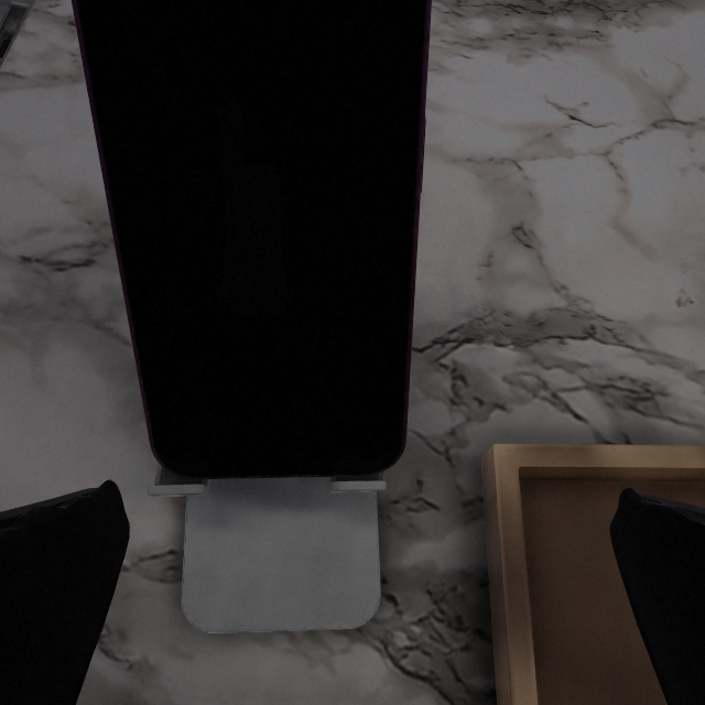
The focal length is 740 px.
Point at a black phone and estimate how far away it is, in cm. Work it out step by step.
Location: (231, 197)
Edge pixels: (113, 239), (417, 239)
Size in pixels = 417 - 113 = 304 px
Real size ≈ 7.1 cm
Depth = focal length · real size / size in pixels = 740 · 7.1 / 304 = 17.3 cm
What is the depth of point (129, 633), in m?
0.250
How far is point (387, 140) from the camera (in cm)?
16.0
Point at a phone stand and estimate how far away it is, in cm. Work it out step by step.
Location: (329, 543)
Edge pixels: (184, 548), (378, 555)
Size in pixels = √((378 - 184)² + (555 - 548)²) = 194 px
Real size ≈ 6.7 cm
Depth = focal length · real size / size in pixels = 740 · 6.7 / 194 = 25.6 cm
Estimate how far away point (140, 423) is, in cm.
27.8
